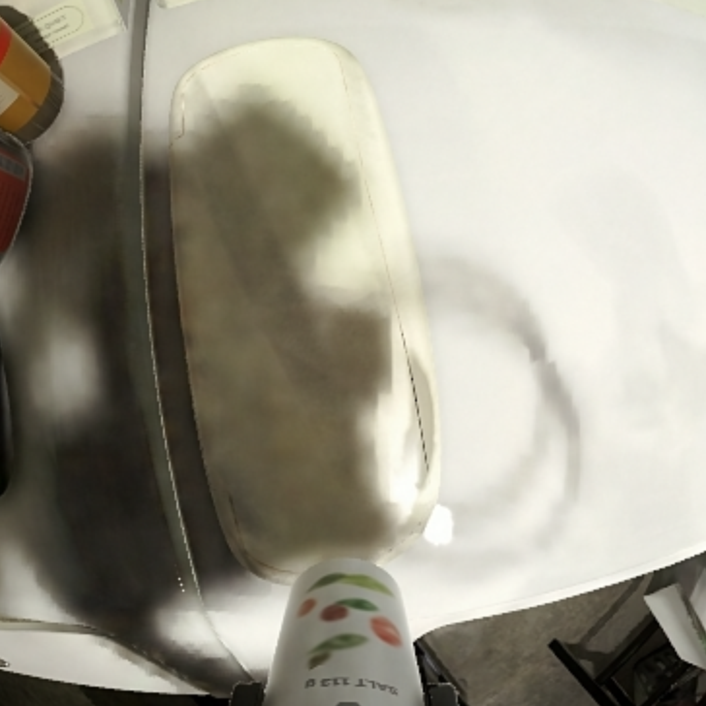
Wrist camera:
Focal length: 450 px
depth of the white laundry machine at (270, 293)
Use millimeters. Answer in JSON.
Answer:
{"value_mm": 224}
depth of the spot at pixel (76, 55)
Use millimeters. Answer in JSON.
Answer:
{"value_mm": 242}
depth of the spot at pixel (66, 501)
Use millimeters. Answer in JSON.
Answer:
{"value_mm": 237}
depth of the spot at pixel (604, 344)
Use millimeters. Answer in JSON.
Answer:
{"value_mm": 228}
